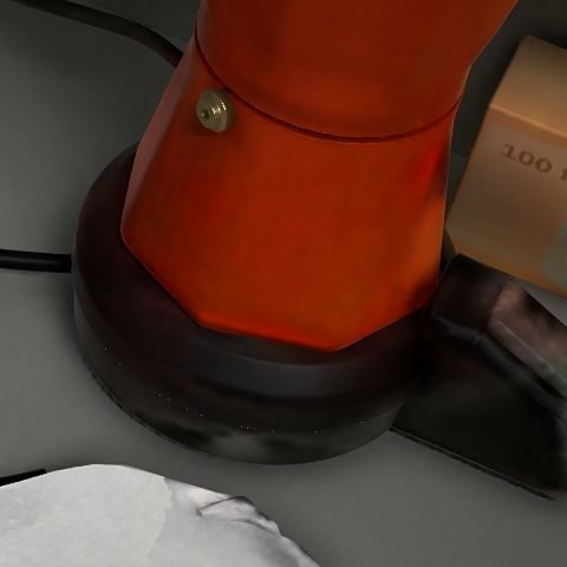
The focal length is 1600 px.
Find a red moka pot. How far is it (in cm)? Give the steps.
Location: (252, 240)
Opposite edges: (158, 106), (446, 188)
Apparent size = sqrt((446 - 158)**2 + (188 - 106)**2) = 299 px
Real size ~ 8.7 cm
Distance from the camera = focal length * real size / apparent size = 1600 * 8.7 / 299 = 46.6 cm
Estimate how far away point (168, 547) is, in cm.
45.8
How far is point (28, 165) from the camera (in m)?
0.576
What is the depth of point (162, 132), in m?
0.463
